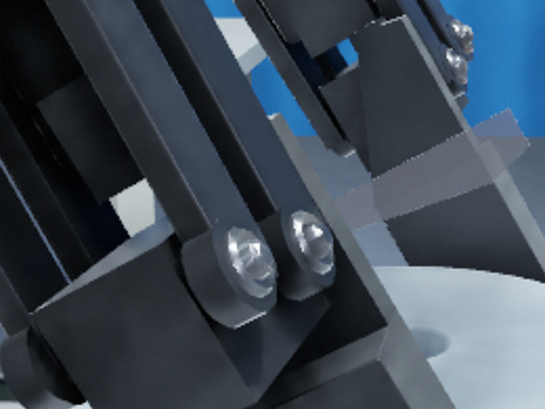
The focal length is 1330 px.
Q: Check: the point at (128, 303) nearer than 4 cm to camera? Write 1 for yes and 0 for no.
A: 0
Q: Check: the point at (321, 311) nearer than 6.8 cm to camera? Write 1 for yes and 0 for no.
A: 0
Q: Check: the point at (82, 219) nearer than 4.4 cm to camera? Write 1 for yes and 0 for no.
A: 0
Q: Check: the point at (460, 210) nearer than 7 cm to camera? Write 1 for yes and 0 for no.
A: 0
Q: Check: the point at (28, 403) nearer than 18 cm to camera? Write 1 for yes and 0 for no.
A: 1
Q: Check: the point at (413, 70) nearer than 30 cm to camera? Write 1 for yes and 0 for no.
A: 1
